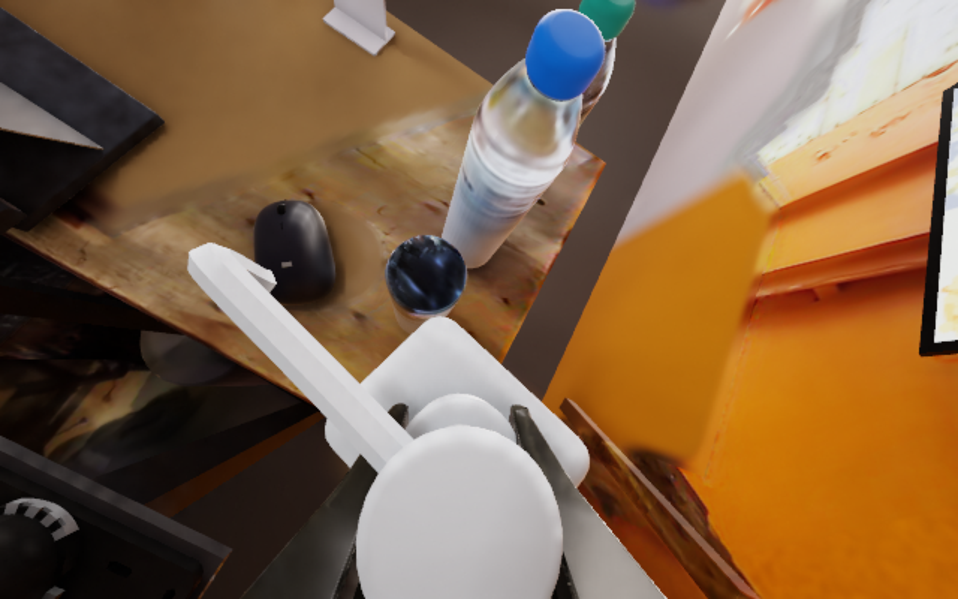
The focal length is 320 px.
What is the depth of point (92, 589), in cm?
19.8
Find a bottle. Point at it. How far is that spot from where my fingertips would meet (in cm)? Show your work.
Where the fingertips would meet: pixel (459, 418), depth ~ 9.8 cm
Bottle: pixel (527, 129), depth ~ 13.8 cm
Forward = object depth - fingertip depth = 13.8 - 9.8 = 4.0 cm
Right of the fingertips ~ 2.7 cm
Down from the fingertips ~ -11.1 cm
Straight-line distance = sqrt(forward**2 + right**2 + down**2) = sqrt(4.0**2 + 2.7**2 + (-11.1)**2) = 12.1 cm
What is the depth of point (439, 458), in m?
0.04
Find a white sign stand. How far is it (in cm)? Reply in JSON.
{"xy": [370, 29], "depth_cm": 34.2}
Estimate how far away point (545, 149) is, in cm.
14.5
